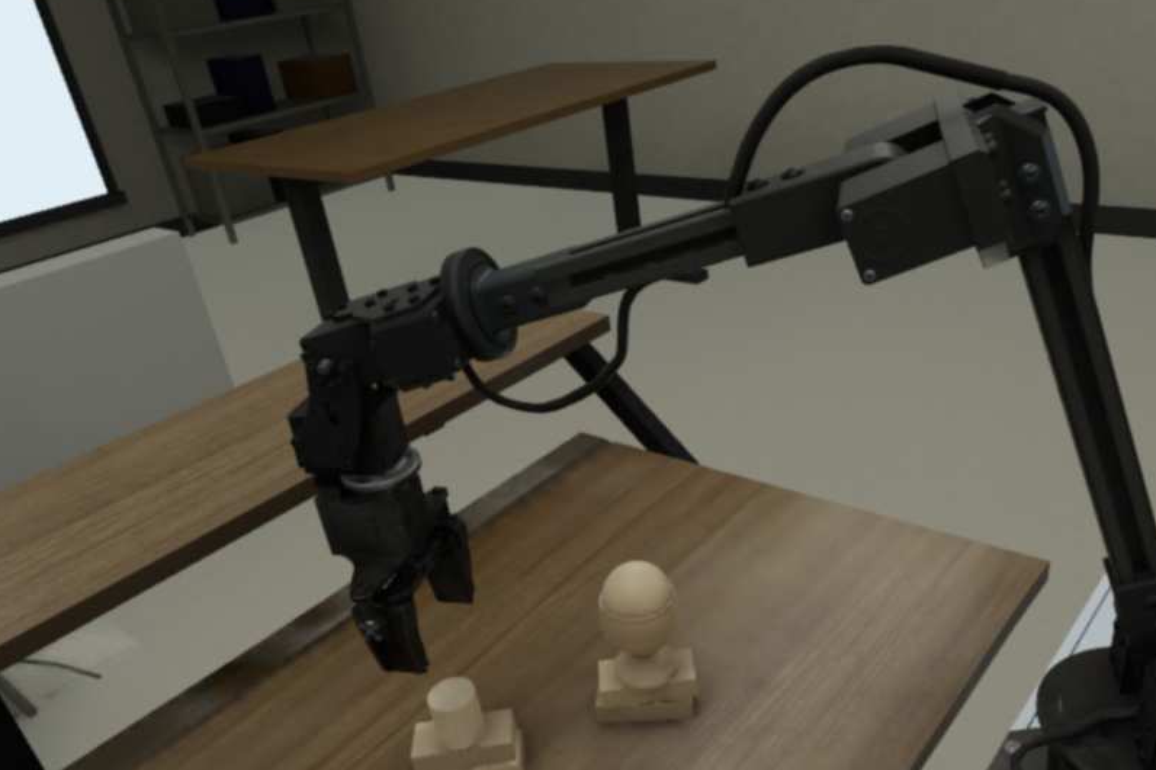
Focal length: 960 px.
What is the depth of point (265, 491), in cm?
64.8
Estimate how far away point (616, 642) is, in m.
0.575
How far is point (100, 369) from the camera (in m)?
2.045
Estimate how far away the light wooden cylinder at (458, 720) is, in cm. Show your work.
Real span ≈ 4.2 cm
Endpoints: (446, 678), (466, 747)
Apparent span = √((466 - 446)² + (747 - 678)²) = 72 px
Distance = focal length · real span / apparent span = 960 · 4.2 / 72 = 56.0 cm
